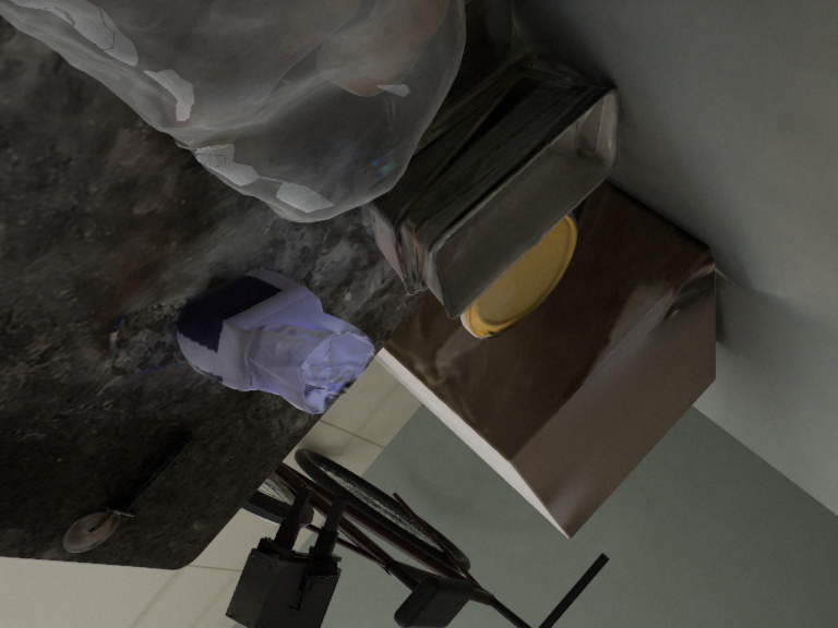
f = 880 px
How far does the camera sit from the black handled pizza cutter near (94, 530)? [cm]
103.9cm
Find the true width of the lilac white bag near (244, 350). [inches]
4.9in
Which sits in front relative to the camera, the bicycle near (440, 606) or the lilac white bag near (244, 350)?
The lilac white bag
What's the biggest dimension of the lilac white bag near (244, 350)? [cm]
19.3cm
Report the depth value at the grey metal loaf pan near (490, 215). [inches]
40.9in
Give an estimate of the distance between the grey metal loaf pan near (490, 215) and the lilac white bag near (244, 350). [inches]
13.4in
